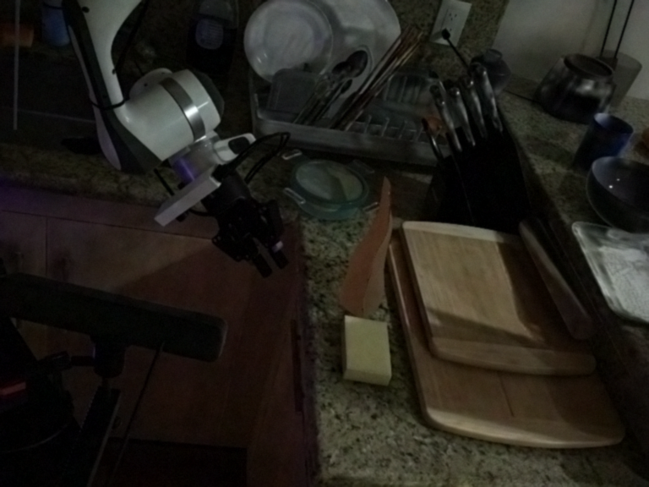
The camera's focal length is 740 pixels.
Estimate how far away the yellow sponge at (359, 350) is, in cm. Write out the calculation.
Actual span ≈ 7.2 cm
Opposite edges: (341, 351), (389, 349)
Apparent span = √((389 - 341)² + (351 - 349)²) = 48 px
Distance = focal length · actual span / apparent span = 740 · 7.2 / 48 = 111.0 cm
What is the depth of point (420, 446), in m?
1.002
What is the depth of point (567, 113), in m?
1.722
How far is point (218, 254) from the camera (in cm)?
146.1
